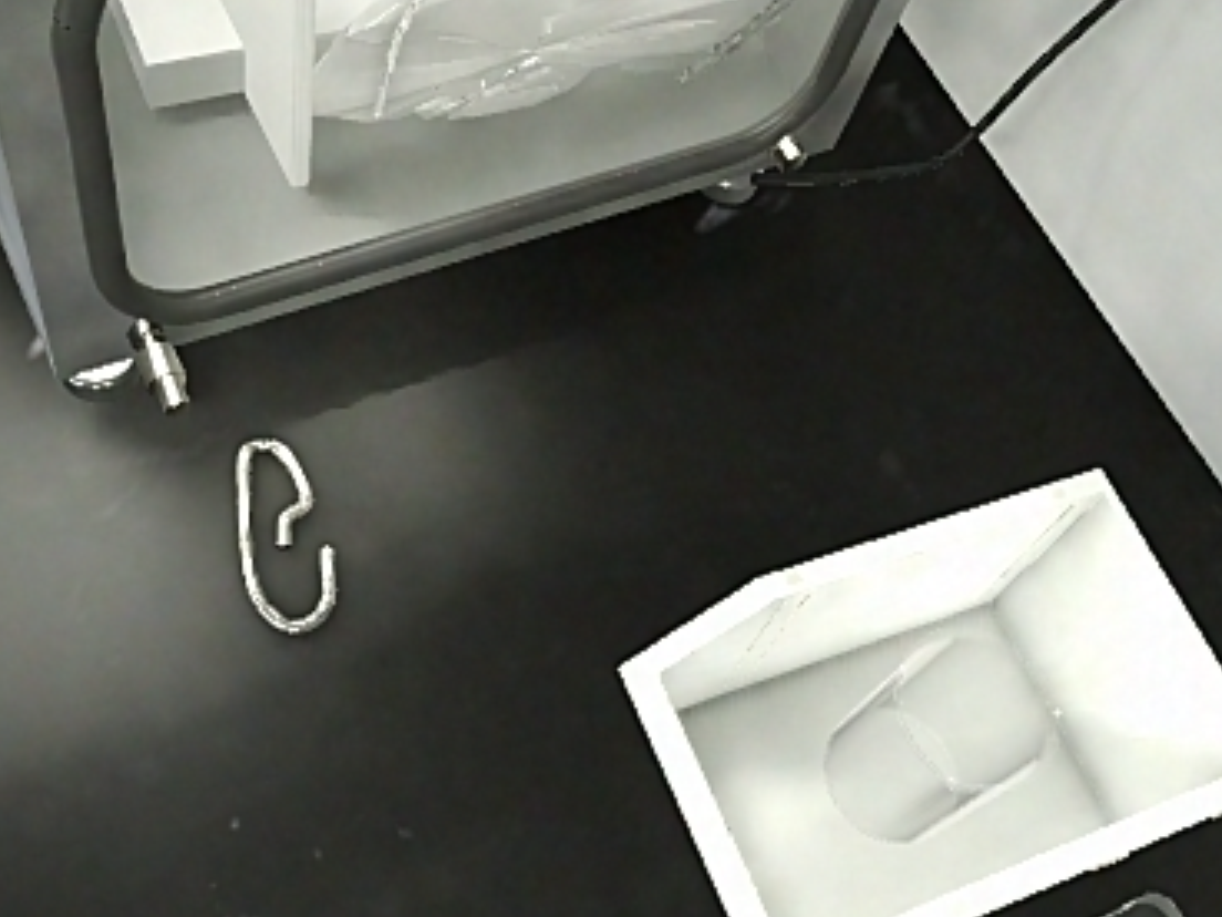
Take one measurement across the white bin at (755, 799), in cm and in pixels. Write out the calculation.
Real size ~ 23.2 cm
Edges: (691, 827), (1185, 611)
Size in the image = sqrt((1185 - 691)**2 + (827 - 611)**2) = 539 px
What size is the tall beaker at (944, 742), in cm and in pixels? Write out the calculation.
Real size ~ 11.1 cm
Edges: (857, 830), (1029, 658)
Size in the image = sqrt((1029 - 857)**2 + (830 - 658)**2) = 243 px
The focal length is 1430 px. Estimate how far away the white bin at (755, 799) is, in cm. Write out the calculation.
Distance from the camera = focal length * real size / size in the image = 1430 * 23.2 / 539 = 61.6 cm
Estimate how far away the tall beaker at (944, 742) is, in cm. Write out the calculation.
Distance from the camera = focal length * real size / size in the image = 1430 * 11.1 / 243 = 65.3 cm
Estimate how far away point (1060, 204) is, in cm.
82.2
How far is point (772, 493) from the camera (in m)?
0.728
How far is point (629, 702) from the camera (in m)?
0.665
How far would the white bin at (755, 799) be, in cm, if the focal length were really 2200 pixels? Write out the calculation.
Distance from the camera = focal length * real size / size in the image = 2200 * 23.2 / 539 = 94.7 cm
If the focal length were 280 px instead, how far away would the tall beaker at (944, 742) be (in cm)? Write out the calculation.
Distance from the camera = focal length * real size / size in the image = 280 * 11.1 / 243 = 12.8 cm
